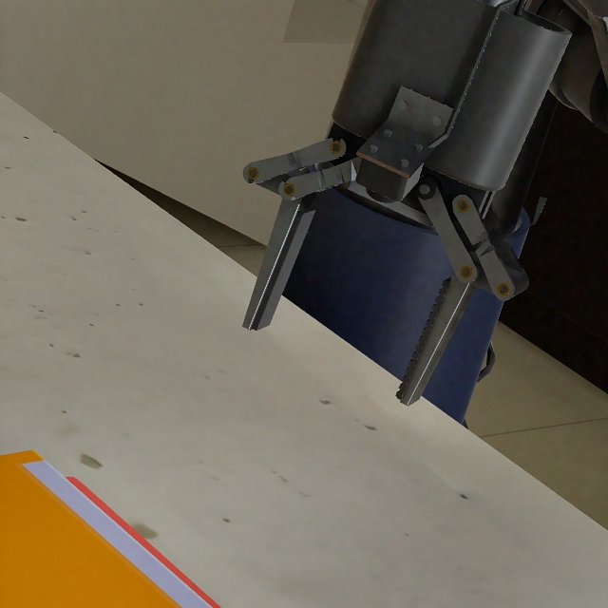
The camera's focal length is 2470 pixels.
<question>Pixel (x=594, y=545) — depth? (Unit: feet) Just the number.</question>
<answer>5.1</answer>
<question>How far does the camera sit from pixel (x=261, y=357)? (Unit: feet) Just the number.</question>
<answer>5.5</answer>
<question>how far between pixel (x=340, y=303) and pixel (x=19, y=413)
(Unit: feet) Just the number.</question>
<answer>1.3</answer>
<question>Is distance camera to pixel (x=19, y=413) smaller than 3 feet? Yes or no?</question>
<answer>no</answer>
